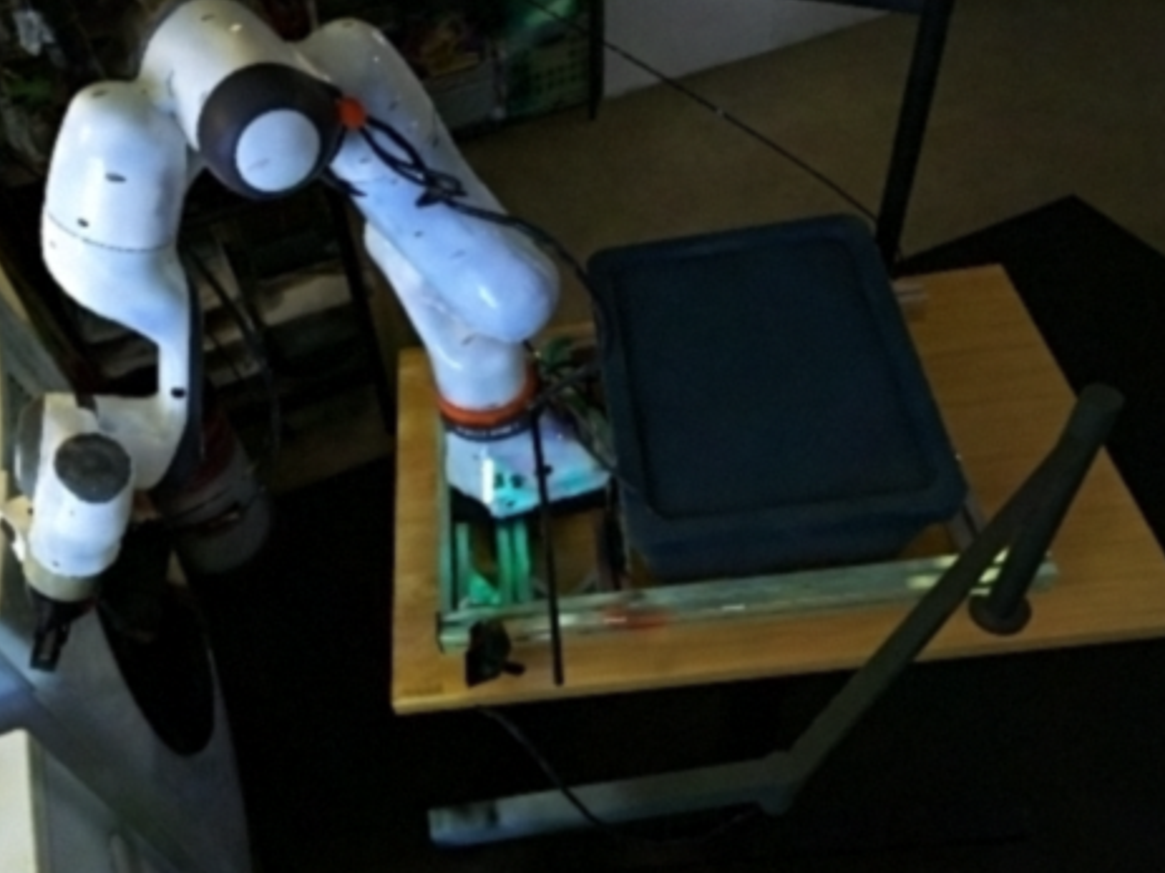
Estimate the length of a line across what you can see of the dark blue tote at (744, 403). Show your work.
Real size ≈ 36.9 cm
Edge pixels: (609, 424), (925, 376)
Size in pixels = sqrt((925 - 609)^2 + (424 - 376)^2) = 320 px
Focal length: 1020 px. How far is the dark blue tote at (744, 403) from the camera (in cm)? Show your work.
Depth = focal length * real size / size in pixels = 1020 * 36.9 / 320 = 117.6 cm
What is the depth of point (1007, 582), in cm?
110.2
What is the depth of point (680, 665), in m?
1.19
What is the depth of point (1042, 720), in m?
1.87
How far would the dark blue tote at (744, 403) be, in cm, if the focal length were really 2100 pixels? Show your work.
Depth = focal length * real size / size in pixels = 2100 * 36.9 / 320 = 242.2 cm
